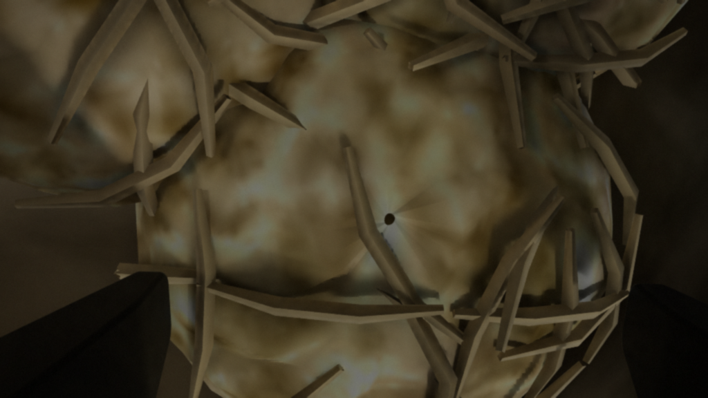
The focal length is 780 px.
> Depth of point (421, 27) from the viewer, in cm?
11.4
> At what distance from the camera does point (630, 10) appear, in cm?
11.6
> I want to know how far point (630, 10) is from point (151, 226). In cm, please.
7.9
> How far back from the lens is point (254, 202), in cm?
11.3
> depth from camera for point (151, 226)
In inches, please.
4.7
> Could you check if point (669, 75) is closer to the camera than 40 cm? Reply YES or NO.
YES
